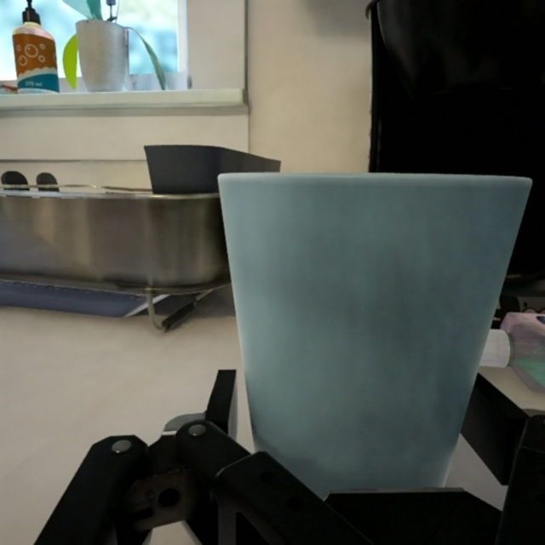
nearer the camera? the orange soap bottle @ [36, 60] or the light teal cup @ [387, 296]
the light teal cup
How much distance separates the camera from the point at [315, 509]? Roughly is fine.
8 cm
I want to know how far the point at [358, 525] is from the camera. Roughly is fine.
8 cm
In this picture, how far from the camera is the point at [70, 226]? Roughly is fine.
34 cm
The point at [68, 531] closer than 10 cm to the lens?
yes
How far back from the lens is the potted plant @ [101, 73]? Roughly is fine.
67 cm
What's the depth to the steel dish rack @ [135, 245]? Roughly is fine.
33 cm
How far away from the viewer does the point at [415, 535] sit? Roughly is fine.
8 cm
